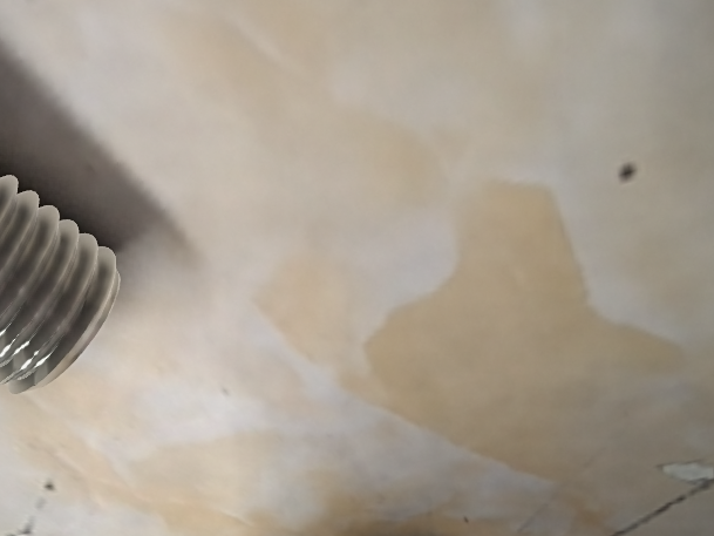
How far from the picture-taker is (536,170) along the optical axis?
6.1 centimetres

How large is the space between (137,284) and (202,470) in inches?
1.17

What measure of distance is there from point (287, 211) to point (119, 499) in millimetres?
51

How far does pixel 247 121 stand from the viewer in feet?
0.191

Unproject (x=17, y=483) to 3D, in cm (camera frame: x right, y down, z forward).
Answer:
(-4.5, 2.9, 8.7)

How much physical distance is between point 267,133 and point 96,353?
3.3cm

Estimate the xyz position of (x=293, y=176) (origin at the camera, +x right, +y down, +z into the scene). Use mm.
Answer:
(-6, -8, 61)

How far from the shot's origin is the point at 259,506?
0.089 meters

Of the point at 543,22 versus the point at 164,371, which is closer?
the point at 543,22

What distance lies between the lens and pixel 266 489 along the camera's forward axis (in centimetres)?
8.7

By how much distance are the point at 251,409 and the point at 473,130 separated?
0.134 feet

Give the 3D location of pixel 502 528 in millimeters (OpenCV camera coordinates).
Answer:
(20, 36, 92)

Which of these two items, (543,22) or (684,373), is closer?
(543,22)

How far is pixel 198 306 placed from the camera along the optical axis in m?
0.069

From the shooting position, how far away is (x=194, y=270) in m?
0.067

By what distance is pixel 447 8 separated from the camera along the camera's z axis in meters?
0.053

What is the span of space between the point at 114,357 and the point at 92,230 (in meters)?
0.016

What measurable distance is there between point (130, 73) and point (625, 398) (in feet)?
0.201

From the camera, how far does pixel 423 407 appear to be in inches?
3.07

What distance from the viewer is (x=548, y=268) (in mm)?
67
